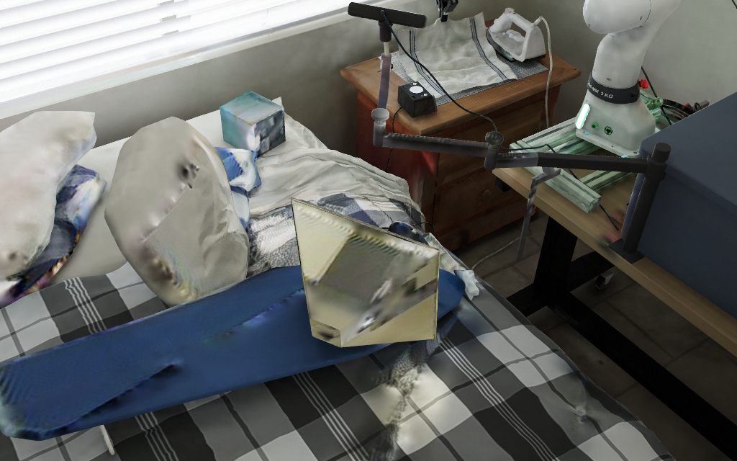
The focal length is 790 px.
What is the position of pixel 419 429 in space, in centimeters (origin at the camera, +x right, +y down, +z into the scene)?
(9.5, 36.8, 146.3)

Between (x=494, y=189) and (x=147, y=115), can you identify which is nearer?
(x=147, y=115)

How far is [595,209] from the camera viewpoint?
6.172 feet

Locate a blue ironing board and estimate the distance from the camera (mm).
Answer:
(219, 333), 1528 mm

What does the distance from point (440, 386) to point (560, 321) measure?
3.790ft

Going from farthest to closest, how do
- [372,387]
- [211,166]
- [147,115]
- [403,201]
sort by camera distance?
[147,115]
[403,201]
[211,166]
[372,387]

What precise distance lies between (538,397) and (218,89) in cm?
140.2

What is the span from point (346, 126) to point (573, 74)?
79.4cm

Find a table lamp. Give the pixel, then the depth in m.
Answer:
[338,258], 1.415 m

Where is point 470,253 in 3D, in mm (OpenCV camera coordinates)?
(361, 83, 2807)

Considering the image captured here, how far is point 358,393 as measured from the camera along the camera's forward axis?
152.2 cm

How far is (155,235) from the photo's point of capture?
4.998ft

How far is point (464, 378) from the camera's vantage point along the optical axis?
155.2 cm

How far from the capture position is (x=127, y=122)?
7.541 ft

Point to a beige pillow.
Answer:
(182, 171)

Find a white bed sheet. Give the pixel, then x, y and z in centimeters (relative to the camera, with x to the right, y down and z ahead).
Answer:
(333, 171), at (-8.9, -15.0, 202.7)

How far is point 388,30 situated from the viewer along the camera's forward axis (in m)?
1.756

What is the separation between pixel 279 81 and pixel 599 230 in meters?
1.175

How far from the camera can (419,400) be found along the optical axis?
4.959 ft

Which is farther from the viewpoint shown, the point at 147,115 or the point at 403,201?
the point at 147,115

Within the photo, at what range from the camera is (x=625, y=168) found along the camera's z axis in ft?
5.311
